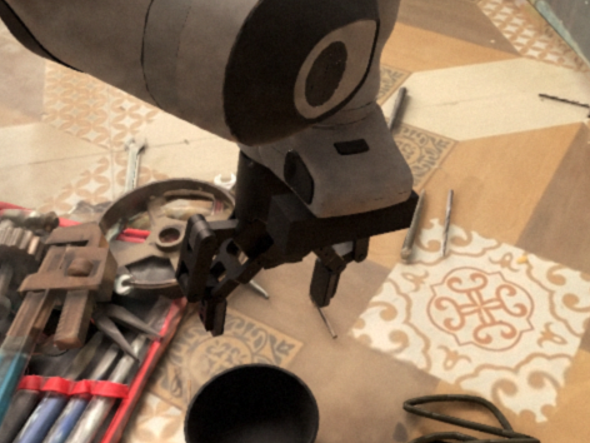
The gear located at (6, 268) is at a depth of 0.678 m.
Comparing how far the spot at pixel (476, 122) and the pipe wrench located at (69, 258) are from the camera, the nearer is the pipe wrench located at (69, 258).
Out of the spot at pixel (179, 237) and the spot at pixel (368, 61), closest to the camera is the spot at pixel (368, 61).
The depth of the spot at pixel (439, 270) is 0.710 m.
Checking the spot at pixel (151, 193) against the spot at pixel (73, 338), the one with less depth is the spot at pixel (73, 338).
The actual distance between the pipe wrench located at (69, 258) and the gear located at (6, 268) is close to 0.060 m.
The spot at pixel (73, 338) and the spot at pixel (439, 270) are 0.347 m apart.
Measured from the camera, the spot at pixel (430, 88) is 0.950 m away.
